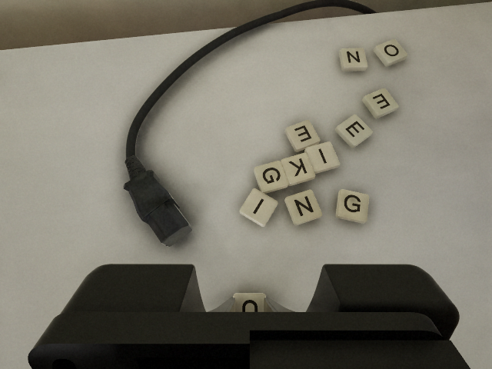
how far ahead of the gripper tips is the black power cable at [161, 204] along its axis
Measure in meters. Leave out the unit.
0.027
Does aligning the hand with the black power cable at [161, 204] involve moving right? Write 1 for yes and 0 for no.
0
